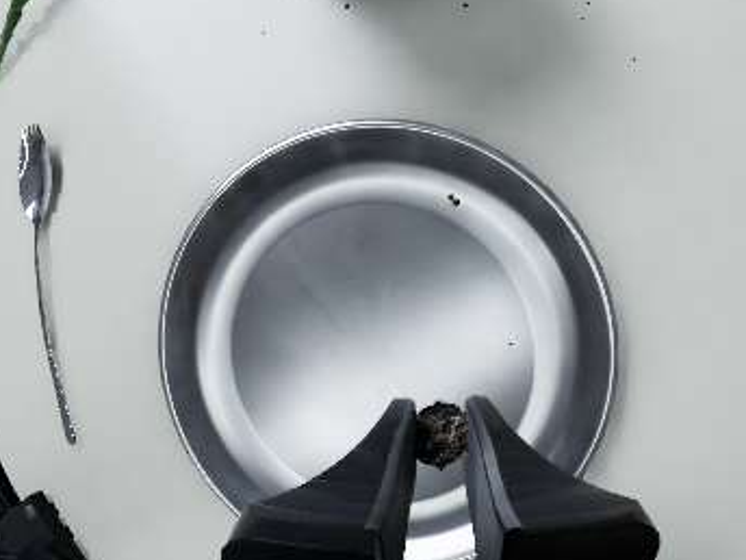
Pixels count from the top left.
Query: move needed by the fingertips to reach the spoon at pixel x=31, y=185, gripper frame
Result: To get to the spoon at pixel x=31, y=185: 26.5 centimeters left, 8.2 centimeters up and 8.1 centimeters forward.
